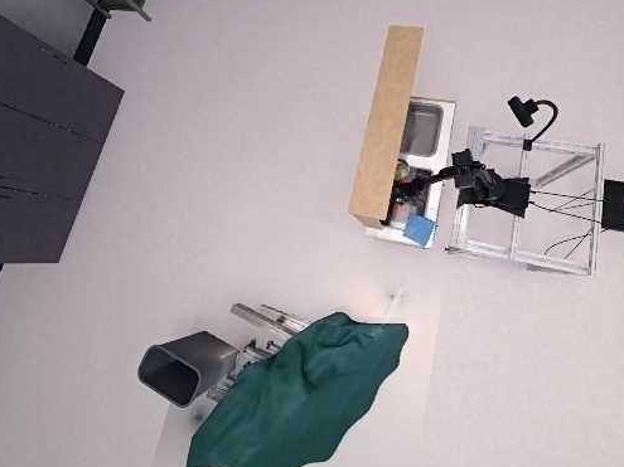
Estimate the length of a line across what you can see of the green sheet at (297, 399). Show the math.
Physical size ~ 60.0 cm
Opposite edges: (253, 363), (343, 436)
Size in pixels = sqrt((343 - 253)**2 + (436 - 363)**2) = 116 px
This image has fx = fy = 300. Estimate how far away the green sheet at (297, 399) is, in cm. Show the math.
Depth = focal length * physical size / size in pixels = 300 * 60.0 / 116 = 155.2 cm
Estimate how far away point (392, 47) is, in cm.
95.8
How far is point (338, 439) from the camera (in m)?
1.574
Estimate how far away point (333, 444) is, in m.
1.562
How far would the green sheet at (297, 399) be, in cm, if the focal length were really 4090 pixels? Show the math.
Depth = focal length * physical size / size in pixels = 4090 * 60.0 / 116 = 2115.5 cm
